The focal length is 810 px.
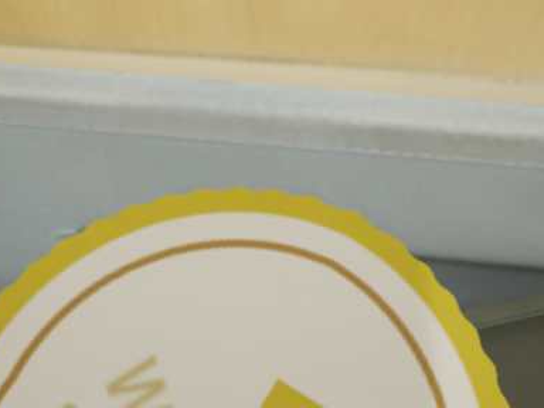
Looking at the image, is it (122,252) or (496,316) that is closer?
(122,252)

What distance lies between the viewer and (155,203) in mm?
114

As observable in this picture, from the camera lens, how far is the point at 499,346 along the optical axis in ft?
0.786

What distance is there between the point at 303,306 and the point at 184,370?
0.018 m

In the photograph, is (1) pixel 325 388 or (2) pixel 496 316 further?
(2) pixel 496 316

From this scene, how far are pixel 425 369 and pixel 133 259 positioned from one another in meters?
0.041

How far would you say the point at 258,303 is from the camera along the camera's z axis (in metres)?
0.108

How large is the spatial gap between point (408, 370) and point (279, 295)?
1.9cm

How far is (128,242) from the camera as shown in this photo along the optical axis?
11.1cm

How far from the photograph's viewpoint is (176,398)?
0.103 meters

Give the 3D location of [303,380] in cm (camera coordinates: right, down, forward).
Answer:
(0.4, 2.3, 10.4)

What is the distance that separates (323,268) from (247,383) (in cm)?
1.9

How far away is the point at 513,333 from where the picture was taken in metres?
0.241

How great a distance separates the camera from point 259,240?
0.366ft

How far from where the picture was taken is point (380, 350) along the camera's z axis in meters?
0.106

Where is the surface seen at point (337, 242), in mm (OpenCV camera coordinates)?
(9, 5, 112)

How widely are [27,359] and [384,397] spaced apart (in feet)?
0.152

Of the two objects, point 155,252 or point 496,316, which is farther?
point 496,316

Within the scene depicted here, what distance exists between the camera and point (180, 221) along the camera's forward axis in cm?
11.3

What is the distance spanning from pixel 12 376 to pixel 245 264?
0.110 ft

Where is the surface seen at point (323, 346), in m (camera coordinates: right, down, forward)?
(0.007, 0.019, 0.106)
